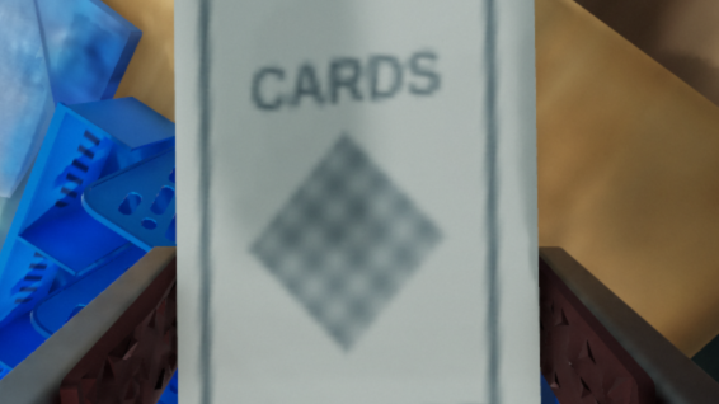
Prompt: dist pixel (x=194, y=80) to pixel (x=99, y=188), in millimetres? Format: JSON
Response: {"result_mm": 164}

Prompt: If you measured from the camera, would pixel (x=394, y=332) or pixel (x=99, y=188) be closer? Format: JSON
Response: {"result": "pixel (x=394, y=332)"}

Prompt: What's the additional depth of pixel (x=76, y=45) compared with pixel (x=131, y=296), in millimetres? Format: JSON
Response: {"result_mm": 203}

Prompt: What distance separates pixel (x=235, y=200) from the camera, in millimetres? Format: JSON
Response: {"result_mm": 82}

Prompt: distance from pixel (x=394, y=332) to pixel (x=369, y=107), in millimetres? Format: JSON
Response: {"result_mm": 37}

